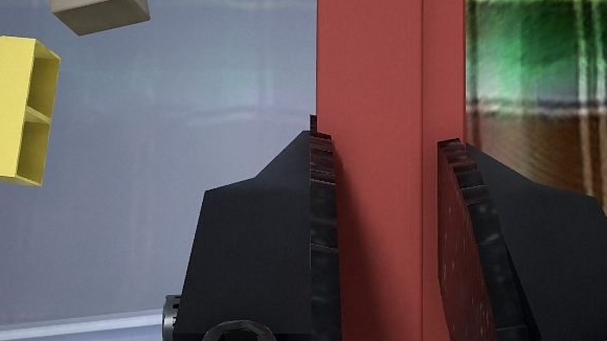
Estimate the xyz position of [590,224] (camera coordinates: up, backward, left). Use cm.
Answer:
(-0.5, -9.2, -2.8)

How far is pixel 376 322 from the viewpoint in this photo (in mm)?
116

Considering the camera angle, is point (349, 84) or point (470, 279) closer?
point (470, 279)

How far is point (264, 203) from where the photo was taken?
96 millimetres

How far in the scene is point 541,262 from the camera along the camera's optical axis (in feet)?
0.282

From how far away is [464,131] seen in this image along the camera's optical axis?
11.9cm

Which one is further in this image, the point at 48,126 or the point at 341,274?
the point at 48,126

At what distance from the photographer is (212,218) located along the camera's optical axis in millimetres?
93

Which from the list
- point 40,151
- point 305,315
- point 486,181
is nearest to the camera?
point 305,315

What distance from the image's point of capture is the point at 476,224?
0.305 feet

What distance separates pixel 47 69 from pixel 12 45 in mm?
22

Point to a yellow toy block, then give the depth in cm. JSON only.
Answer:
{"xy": [21, 77], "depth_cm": 30.1}

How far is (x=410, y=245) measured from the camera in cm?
11.6

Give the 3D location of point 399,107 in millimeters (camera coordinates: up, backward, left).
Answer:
(8, -118, -12)

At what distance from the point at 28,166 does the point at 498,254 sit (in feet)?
0.840

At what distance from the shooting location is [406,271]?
11.6cm

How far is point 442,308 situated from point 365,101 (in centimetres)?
2.7
